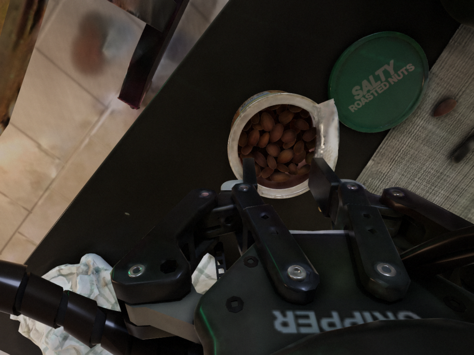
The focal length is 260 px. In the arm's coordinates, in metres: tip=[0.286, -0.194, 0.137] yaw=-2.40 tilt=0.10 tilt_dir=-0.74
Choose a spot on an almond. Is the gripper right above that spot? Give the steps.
Almond: pixel (278, 127)
Where the gripper would land: (269, 147)
Offset right in the image ≈ 0.006 m
Offset up in the image ≈ 0.019 m
Image right, in the arm's axes = (cos(yaw), sin(yaw)) = (cos(-2.40), sin(-2.40)) = (-0.737, -0.675)
Image up, in the arm's axes = (-sin(yaw), cos(yaw)) = (0.675, -0.737)
Move = offset right × image right + offset up × image up = 0.006 × (-0.737, -0.675) + 0.019 × (0.675, -0.737) = (0.008, -0.018) m
Goal = tip + move = (0.286, -0.194) + (0.008, -0.018) = (0.294, -0.212) m
Length of the move = √(0.008² + (-0.018)²) = 0.01970 m
Lined up (within 0.02 m)? 0.01970 < 0.02, so yes
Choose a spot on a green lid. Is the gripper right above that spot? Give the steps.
Green lid: pixel (374, 101)
Where the gripper would land: (269, 147)
Offset right in the image ≈ 0.101 m
Offset up in the image ≈ 0.036 m
Image right, in the arm's axes = (cos(yaw), sin(yaw)) = (cos(-2.40), sin(-2.40)) = (-0.737, -0.675)
Image up, in the arm's axes = (-sin(yaw), cos(yaw)) = (0.675, -0.737)
Move = offset right × image right + offset up × image up = 0.101 × (-0.737, -0.675) + 0.036 × (0.675, -0.737) = (-0.050, -0.095) m
Goal = tip + move = (0.286, -0.194) + (-0.050, -0.095) = (0.236, -0.289) m
Length of the move = √((-0.050)² + (-0.095)²) = 0.107 m
Lined up (within 0.02 m)? 0.107 ≥ 0.02, so no
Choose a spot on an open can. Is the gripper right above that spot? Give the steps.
Open can: pixel (326, 140)
Where the gripper would land: (269, 147)
Offset right in the image ≈ 0.040 m
Offset up in the image ≈ 0.012 m
Image right, in the arm's axes = (cos(yaw), sin(yaw)) = (cos(-2.40), sin(-2.40)) = (-0.737, -0.675)
Image up, in the arm's axes = (-sin(yaw), cos(yaw)) = (0.675, -0.737)
Move = offset right × image right + offset up × image up = 0.040 × (-0.737, -0.675) + 0.012 × (0.675, -0.737) = (-0.021, -0.036) m
Goal = tip + move = (0.286, -0.194) + (-0.021, -0.036) = (0.265, -0.230) m
Length of the move = √((-0.021)² + (-0.036)²) = 0.042 m
Lined up (within 0.02 m)? 0.042 ≥ 0.02, so no
